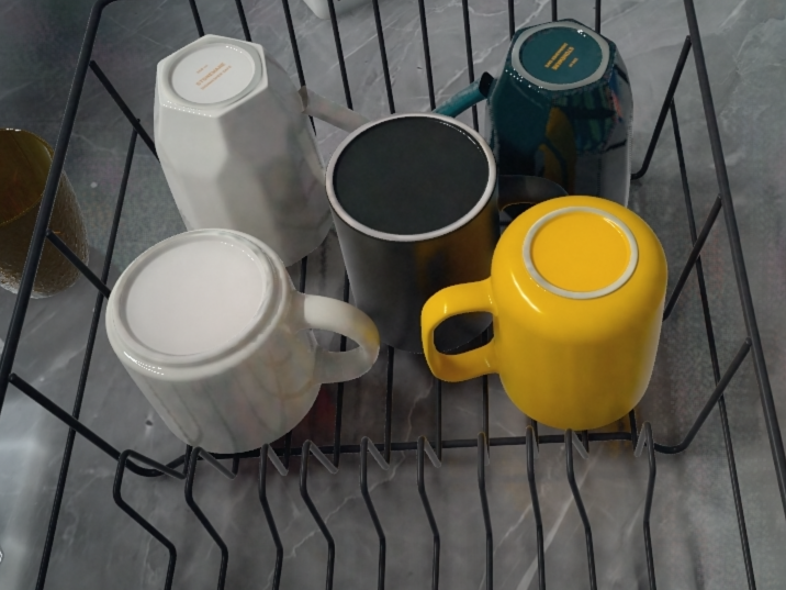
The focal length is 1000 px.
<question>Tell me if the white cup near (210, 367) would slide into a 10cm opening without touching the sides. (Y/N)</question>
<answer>Y.</answer>
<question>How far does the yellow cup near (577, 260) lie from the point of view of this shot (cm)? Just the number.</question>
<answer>45.0</answer>
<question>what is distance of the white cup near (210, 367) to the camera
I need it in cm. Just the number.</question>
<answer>44.2</answer>
